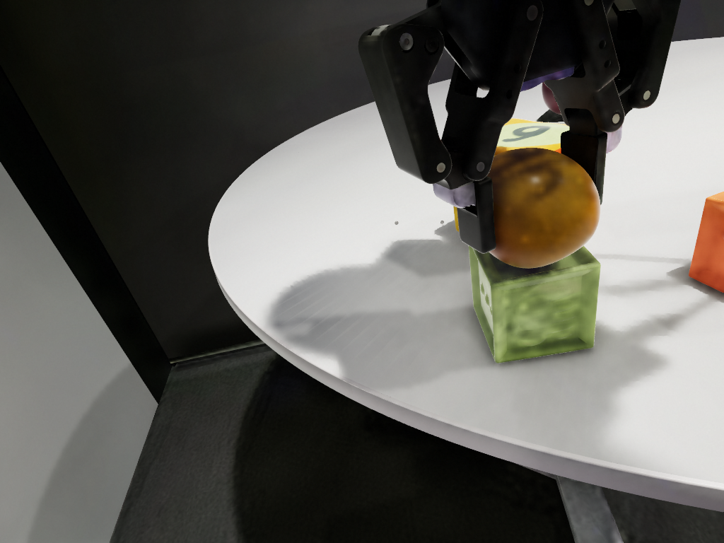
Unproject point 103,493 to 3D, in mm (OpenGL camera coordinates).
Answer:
(-590, -507, -997)

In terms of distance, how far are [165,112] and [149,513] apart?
0.96 m

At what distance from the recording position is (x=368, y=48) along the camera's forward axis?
0.16 m

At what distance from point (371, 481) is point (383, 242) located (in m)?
0.79

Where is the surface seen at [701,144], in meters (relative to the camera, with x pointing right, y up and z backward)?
(0.336, 0.125, -0.432)

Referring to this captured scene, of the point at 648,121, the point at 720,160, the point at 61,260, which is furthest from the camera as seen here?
the point at 61,260

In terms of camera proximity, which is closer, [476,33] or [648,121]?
[476,33]

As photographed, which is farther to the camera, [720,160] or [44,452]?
[44,452]

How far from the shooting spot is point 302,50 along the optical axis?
102.9 cm

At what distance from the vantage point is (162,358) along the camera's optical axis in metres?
1.42

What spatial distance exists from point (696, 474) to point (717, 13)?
4.416ft

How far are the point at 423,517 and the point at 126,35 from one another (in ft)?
4.03

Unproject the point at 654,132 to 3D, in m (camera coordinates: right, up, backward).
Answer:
(0.322, 0.153, -0.482)

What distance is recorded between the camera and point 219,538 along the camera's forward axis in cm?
94.8

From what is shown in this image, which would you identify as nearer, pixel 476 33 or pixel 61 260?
pixel 476 33

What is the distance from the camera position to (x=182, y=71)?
1.03 meters

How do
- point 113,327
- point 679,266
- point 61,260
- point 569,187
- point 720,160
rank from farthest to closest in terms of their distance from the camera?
point 113,327 → point 61,260 → point 720,160 → point 679,266 → point 569,187

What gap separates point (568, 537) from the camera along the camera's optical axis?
32.45 inches

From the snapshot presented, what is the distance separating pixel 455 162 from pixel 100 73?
44.40 inches

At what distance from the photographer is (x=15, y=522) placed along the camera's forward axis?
76.3 centimetres

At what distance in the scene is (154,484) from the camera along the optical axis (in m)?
1.09

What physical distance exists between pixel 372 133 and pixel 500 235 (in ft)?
1.81

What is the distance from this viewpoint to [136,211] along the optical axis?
3.886 feet
